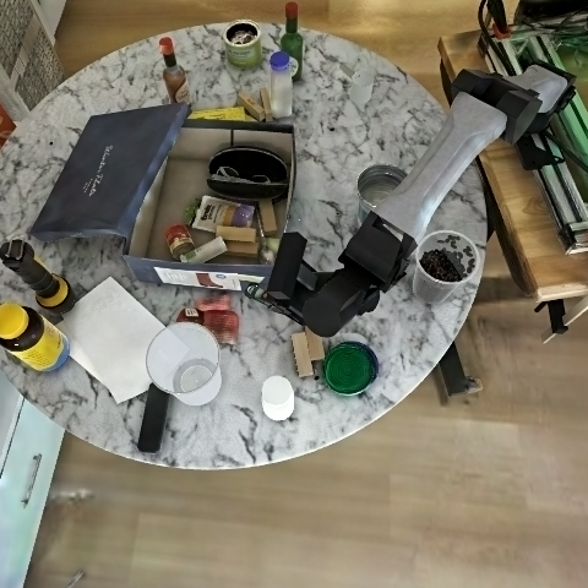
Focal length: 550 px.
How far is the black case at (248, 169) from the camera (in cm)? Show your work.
Actual size ≈ 10.6 cm
Edges: (245, 199), (252, 146)
Size in the image = sqrt((252 - 245)^2 + (199 - 146)^2) = 53 px
Distance = focal length * actual size / size in the image = 550 * 10.6 / 53 = 110.0 cm
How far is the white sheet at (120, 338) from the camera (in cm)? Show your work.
Actual size ≈ 13.8 cm
Edges: (89, 358), (154, 317)
Size in the image = sqrt((154 - 89)^2 + (358 - 317)^2) = 77 px
Distance = focal length * actual size / size in the image = 550 * 13.8 / 77 = 98.6 cm
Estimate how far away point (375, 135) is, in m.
1.157
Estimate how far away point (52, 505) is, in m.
1.628
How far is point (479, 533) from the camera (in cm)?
148.6
